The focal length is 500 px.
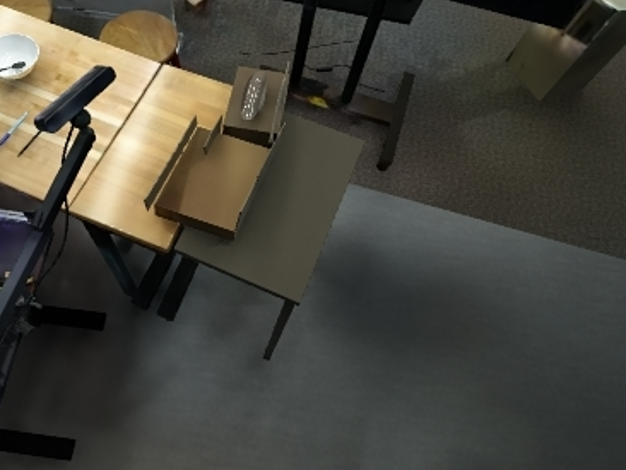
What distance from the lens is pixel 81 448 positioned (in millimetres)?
1892

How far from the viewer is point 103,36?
6.432ft

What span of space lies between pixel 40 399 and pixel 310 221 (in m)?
1.416

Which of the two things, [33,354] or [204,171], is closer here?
[204,171]

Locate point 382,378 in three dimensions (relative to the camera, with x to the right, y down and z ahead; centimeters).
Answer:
(27.6, 60.7, 221.9)

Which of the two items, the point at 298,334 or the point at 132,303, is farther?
the point at 298,334

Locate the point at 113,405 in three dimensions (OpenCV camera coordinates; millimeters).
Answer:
(-823, 704, 1975)

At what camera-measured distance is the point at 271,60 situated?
284.6 cm

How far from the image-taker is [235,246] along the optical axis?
4.439 feet

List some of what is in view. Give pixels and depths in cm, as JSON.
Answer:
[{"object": "cardboard carton", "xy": [214, 193], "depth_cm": 133.5}]

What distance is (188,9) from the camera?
2.918 m

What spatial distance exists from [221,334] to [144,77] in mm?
1146

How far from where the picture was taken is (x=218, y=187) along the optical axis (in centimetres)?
134.5

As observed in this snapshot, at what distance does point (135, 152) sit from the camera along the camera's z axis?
4.650ft

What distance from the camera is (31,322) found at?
6.269ft

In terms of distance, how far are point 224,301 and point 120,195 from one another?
980mm

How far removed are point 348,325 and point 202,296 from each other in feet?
2.166

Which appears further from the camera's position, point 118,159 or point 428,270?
point 428,270
